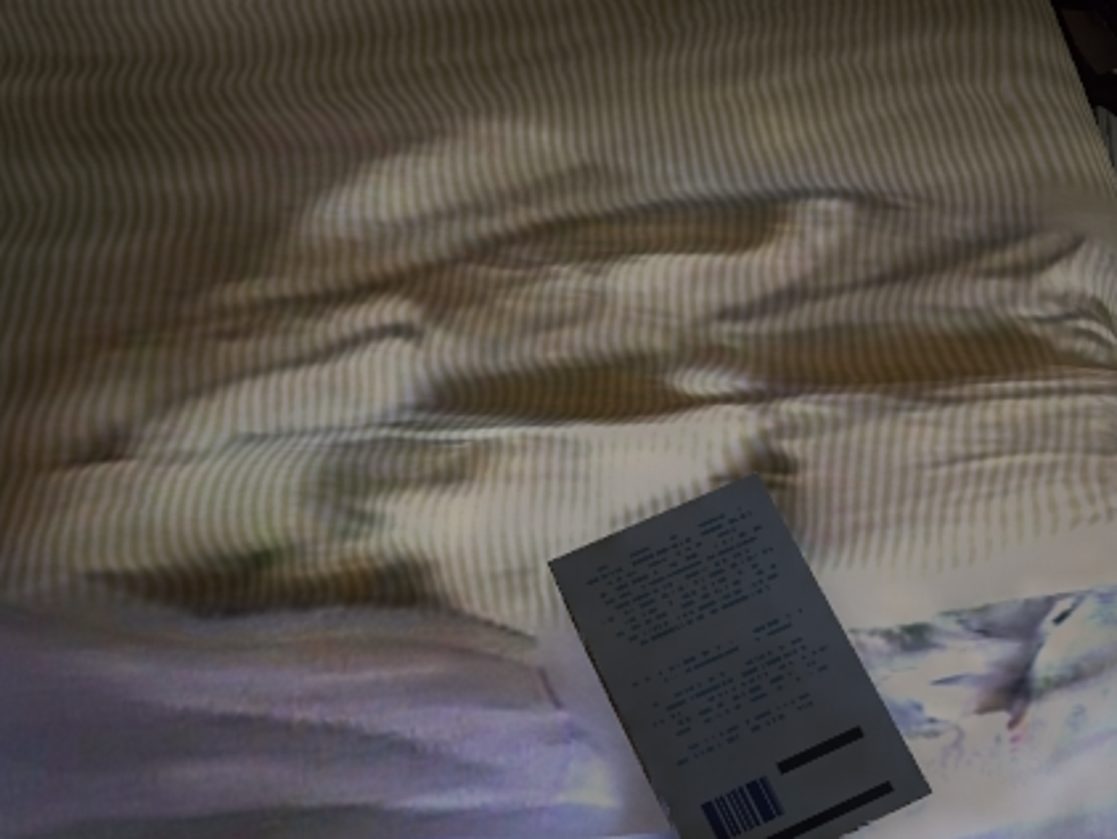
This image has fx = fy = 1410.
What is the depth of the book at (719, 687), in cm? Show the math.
Physical size ≈ 12.9 cm
Edges: (624, 733), (841, 629)
Size in pixels = √((841 - 624)² + (733 - 629)²) = 241 px
Depth = focal length × physical size / size in pixels = 1410 × 12.9 / 241 = 75.5 cm
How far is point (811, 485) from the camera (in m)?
0.783
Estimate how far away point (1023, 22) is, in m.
0.942
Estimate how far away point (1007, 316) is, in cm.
84.2
